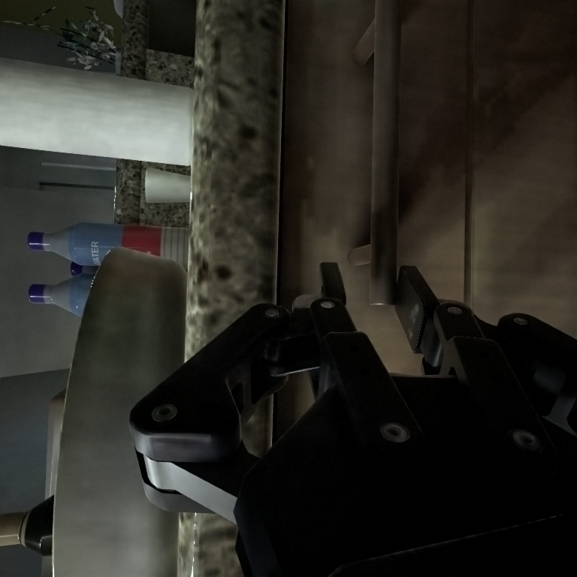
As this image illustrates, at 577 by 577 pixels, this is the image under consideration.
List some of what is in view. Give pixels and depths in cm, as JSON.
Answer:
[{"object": "white cup", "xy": [168, 182], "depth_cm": 53.1}, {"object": "plant", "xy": [118, 53], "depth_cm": 83.9}]

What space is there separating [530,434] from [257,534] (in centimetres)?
5.4

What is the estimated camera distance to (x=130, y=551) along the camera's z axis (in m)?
0.19

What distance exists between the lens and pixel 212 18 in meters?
0.15

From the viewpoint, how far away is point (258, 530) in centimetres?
6.3

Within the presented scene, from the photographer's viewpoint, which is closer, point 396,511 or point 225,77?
point 396,511

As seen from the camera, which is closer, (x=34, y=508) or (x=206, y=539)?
(x=206, y=539)

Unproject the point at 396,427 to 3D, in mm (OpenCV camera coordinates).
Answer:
(21, 27, 72)

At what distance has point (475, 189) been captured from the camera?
8.78 inches

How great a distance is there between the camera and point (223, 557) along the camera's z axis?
6.02 inches

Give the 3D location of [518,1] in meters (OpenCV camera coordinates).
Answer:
(0.144, -0.180, 0.234)

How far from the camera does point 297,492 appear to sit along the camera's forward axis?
0.222ft

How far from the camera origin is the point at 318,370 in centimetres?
12.9

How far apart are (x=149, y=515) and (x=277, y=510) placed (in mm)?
164

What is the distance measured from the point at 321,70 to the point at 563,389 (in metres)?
0.18

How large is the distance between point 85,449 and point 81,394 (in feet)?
0.09

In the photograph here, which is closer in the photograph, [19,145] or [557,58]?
[557,58]

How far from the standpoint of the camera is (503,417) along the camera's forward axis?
0.251 feet
